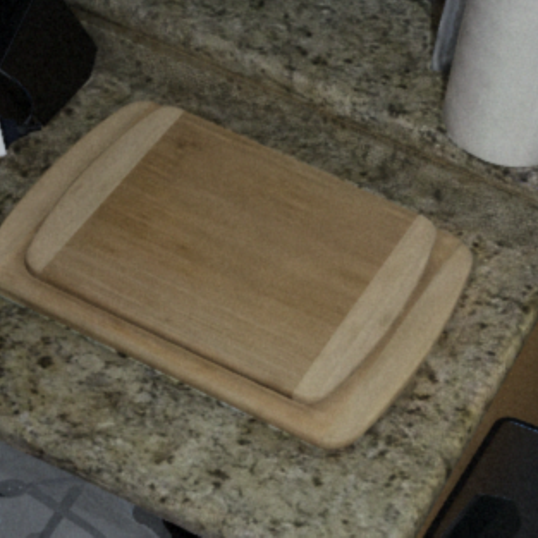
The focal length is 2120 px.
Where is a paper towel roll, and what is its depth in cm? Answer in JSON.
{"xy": [533, 9], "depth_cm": 205.2}
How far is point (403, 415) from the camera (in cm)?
207.9
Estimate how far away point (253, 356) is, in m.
2.058
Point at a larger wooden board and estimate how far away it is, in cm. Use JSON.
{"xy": [372, 380], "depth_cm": 208.2}
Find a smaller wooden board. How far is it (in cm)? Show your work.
Pixel: (329, 253)
Opposite edges: (77, 176), (393, 325)
Size in the image = sqrt((393 - 77)^2 + (325 - 176)^2) = 349 px
Actual size: about 36.8 cm
Depth = focal length * actual size / size in the image = 2120 * 36.8 / 349 = 223.5 cm
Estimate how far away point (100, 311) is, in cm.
209.0
